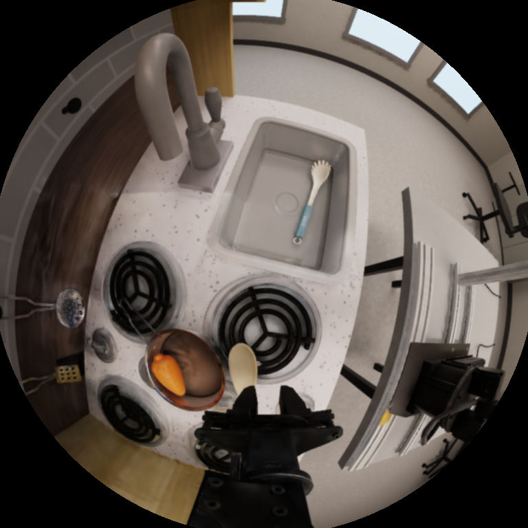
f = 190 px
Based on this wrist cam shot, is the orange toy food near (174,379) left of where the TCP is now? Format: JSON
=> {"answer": true}
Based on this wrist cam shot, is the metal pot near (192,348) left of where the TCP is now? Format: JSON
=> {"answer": true}
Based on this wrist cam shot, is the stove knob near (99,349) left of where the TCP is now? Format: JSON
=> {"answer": true}
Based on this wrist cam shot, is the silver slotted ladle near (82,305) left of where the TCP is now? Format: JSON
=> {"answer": true}
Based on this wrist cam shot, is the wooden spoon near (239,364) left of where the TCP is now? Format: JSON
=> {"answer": true}
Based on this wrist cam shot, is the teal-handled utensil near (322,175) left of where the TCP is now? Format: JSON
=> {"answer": false}
